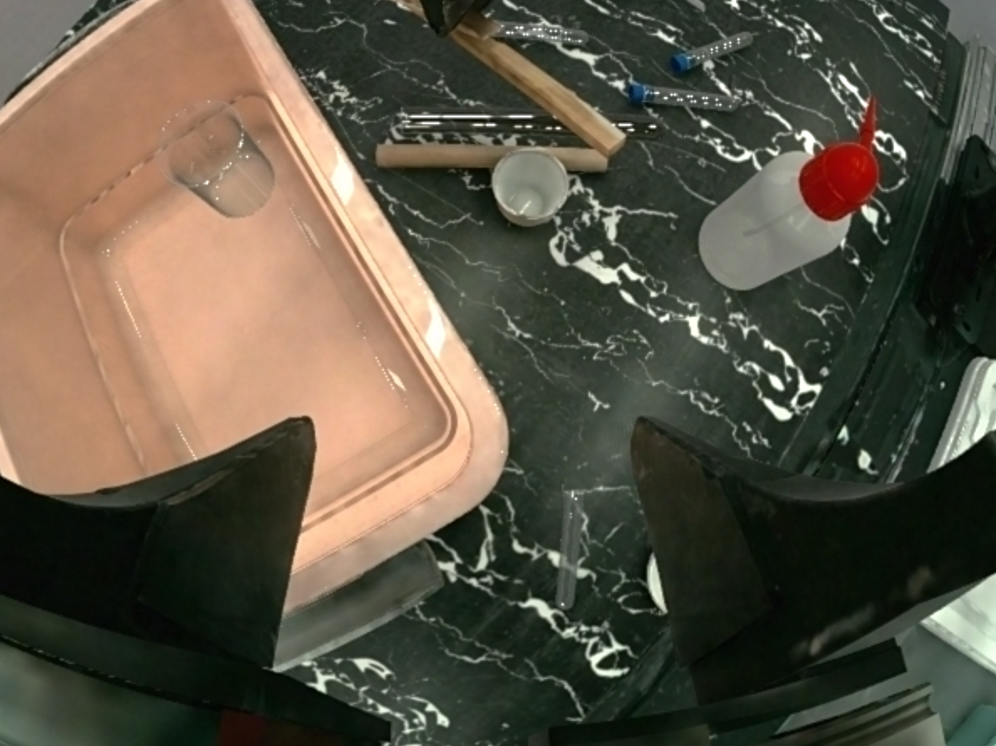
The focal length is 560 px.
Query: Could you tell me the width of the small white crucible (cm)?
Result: 4.7 cm
